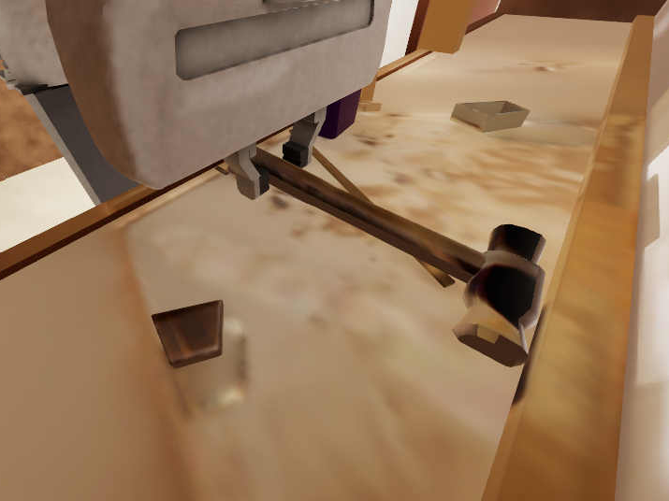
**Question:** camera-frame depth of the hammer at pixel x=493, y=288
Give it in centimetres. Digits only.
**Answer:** 14.0

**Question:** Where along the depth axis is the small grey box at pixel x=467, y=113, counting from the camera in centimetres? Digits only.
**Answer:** 41.1

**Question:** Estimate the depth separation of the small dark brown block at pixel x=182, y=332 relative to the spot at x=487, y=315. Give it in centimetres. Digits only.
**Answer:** 3.3

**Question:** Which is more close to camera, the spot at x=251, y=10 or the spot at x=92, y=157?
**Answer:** spot at x=251, y=10

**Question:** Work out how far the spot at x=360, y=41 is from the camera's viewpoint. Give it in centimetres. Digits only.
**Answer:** 17.8

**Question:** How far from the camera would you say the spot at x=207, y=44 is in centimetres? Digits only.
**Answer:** 9.5

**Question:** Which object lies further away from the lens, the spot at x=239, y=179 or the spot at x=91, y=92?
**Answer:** spot at x=239, y=179

